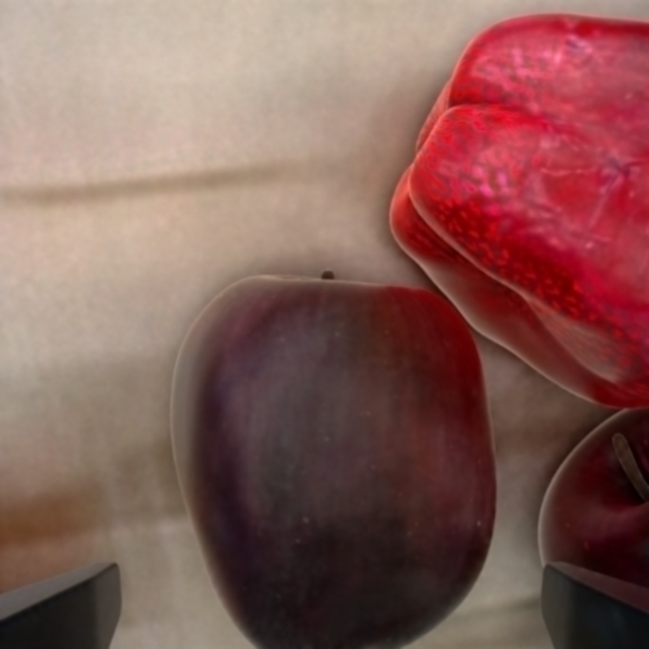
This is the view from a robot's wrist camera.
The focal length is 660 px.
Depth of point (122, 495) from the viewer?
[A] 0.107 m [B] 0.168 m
[B] 0.168 m
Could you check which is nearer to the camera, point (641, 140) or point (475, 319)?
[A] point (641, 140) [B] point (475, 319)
[A] point (641, 140)
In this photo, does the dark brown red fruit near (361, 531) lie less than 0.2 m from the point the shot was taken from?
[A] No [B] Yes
[B] Yes
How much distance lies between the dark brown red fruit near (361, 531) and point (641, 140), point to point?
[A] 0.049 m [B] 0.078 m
[B] 0.078 m
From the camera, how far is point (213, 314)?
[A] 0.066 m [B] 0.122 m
[B] 0.122 m
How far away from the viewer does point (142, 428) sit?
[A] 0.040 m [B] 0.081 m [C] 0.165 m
[C] 0.165 m
